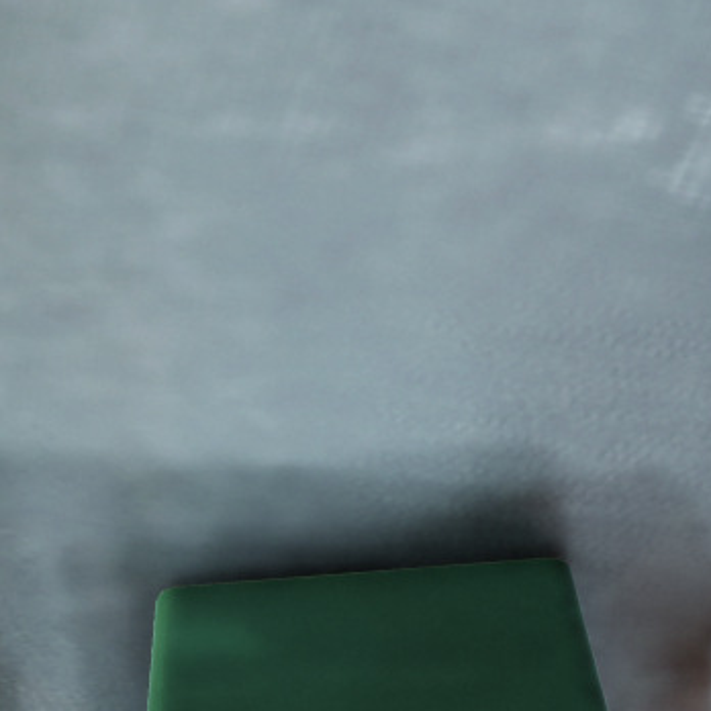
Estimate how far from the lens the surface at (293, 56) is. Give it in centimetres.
Measured from the camera, the surface at (293, 56) is 11.8cm away.
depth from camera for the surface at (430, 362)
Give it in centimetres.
Along the camera's viewing axis, the surface at (430, 362) is 13.4cm out.
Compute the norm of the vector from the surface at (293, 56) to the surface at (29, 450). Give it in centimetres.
The actual distance between the surface at (293, 56) and the surface at (29, 450) is close to 4.1cm.
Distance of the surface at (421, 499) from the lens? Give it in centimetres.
Judging by eye, the surface at (421, 499) is 14.2cm from the camera.
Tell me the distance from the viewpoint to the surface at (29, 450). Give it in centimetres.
The range from the camera to the surface at (29, 450) is 13.6cm.
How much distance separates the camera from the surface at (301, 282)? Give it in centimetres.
The photo places the surface at (301, 282) at a depth of 12.9cm.
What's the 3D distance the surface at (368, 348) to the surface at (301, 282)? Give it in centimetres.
From the surface at (368, 348) to the surface at (301, 282) it is 0.8cm.
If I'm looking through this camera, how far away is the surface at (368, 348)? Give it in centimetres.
The distance between the lens and the surface at (368, 348) is 13.2cm.
